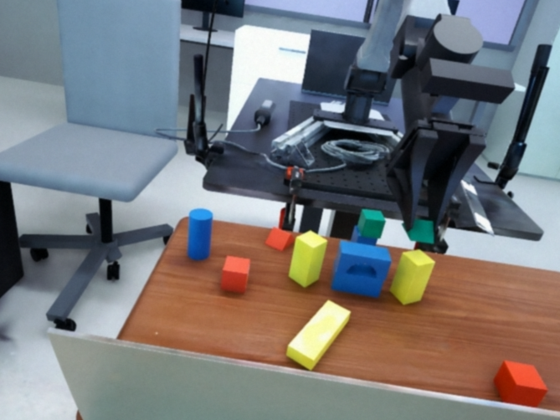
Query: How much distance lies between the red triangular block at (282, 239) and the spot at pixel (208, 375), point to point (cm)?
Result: 37.5 centimeters
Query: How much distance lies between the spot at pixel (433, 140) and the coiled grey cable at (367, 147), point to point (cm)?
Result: 47.4 centimeters
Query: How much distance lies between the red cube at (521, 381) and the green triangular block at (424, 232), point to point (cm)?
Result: 17.8 centimeters
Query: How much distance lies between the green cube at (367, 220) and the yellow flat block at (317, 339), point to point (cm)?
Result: 21.1 centimeters
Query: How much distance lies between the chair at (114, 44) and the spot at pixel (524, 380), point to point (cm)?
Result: 159.0 centimeters
